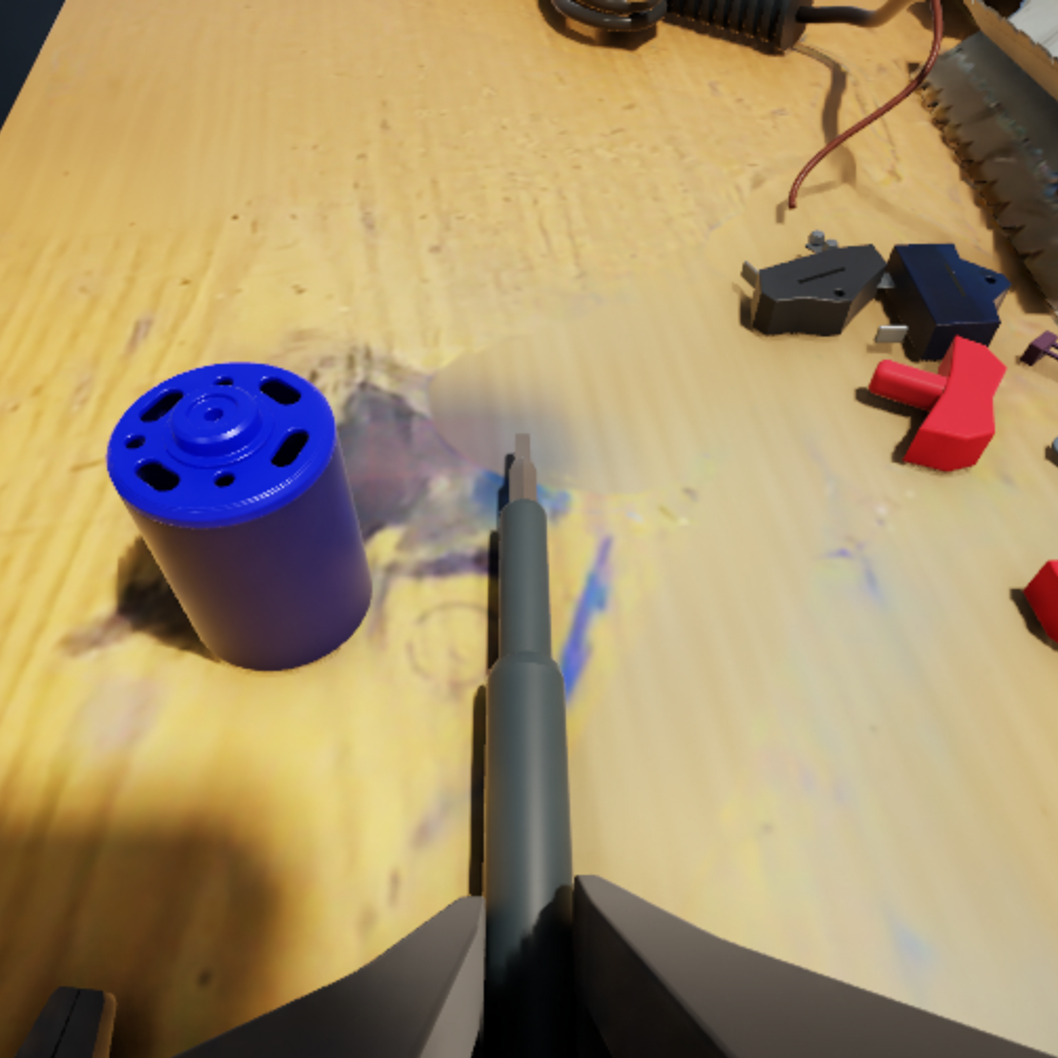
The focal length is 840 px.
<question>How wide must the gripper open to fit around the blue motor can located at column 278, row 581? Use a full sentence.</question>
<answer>Side to side, the width of the blue motor can located at column 278, row 581 is about 26mm.</answer>
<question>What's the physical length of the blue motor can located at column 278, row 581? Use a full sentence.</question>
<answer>From one end to the other, the blue motor can located at column 278, row 581 is roughly 41mm.</answer>
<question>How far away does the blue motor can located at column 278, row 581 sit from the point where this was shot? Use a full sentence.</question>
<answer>The estimated depth of the blue motor can located at column 278, row 581 from the camera is 103mm.</answer>
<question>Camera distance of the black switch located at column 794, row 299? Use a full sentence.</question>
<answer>Measured from the camera, the black switch located at column 794, row 299 is 155mm away.</answer>
